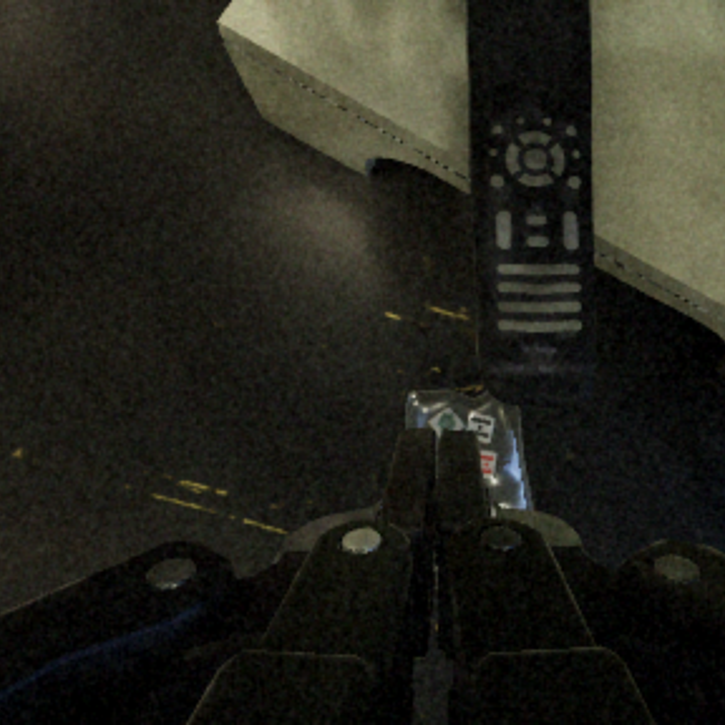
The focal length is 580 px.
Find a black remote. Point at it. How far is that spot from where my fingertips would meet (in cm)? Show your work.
Where the fingertips would meet: pixel (437, 479), depth ≈ 11.2 cm
Black remote: pixel (524, 139), depth ≈ 26.2 cm
Ahead = object depth − fingertip depth = 26.2 − 11.2 = 15.0 cm
Right of the fingertips ≈ 3.7 cm
Down from the fingertips ≈ -12.4 cm
Total distance = √(ahead² + right² + down²) = √(15.0² + 3.7² + (-12.4)²) = 19.8 cm
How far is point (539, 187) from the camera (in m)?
0.259
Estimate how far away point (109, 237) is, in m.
0.366
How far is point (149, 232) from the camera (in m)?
0.367
